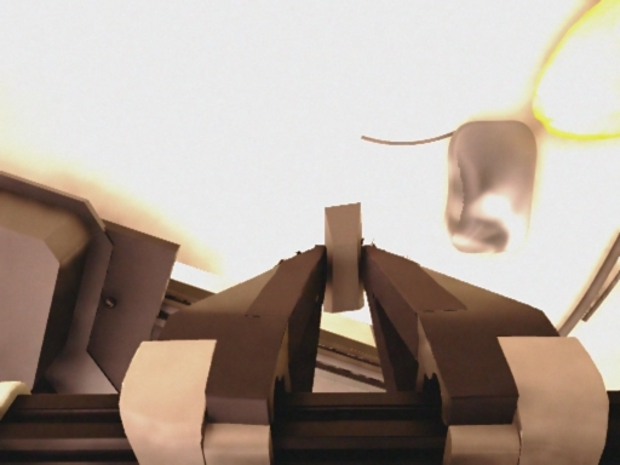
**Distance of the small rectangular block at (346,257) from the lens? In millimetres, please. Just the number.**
151

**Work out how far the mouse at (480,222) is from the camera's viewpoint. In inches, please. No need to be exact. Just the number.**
12

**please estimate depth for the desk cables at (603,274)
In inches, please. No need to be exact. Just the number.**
14

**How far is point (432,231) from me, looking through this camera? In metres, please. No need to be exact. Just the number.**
0.36

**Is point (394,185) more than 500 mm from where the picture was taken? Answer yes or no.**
No.

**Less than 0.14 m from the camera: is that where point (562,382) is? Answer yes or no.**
Yes.

